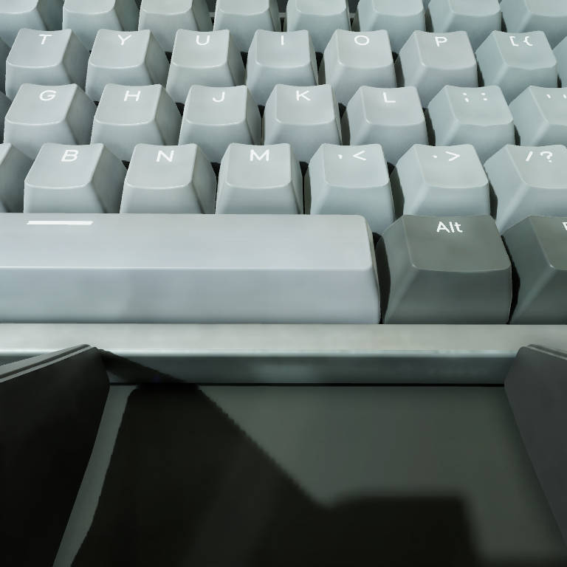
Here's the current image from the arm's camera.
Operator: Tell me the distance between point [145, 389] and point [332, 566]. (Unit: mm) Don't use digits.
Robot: forty-nine millimetres
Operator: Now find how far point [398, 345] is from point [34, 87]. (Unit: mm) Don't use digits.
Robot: ninety-eight millimetres
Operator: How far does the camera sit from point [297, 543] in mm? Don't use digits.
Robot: ninety-four millimetres
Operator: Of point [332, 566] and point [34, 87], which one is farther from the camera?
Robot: point [34, 87]
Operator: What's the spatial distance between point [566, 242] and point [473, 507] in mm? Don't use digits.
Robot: fifty millimetres
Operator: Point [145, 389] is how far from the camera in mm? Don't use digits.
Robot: one hundred twelve millimetres
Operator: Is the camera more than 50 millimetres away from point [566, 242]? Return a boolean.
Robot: true
